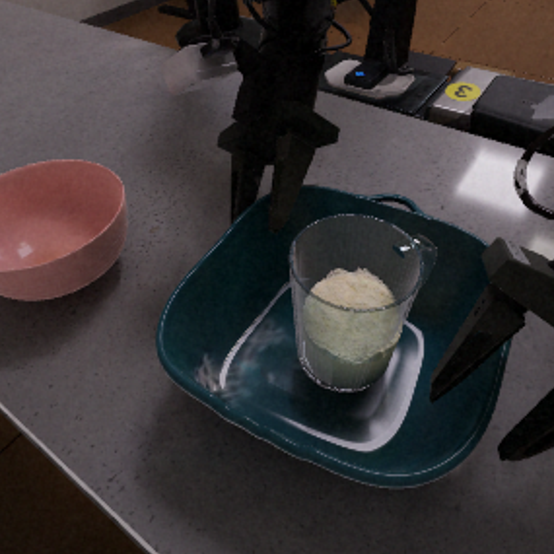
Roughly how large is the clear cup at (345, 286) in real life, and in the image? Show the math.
Actual span ~ 12.2 cm
Edges: (304, 370), (380, 219)
Apparent span = sqrt((380 - 304)**2 + (370 - 219)**2) = 169 px
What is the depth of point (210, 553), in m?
0.270
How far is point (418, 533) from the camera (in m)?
0.274
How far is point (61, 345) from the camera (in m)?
0.376
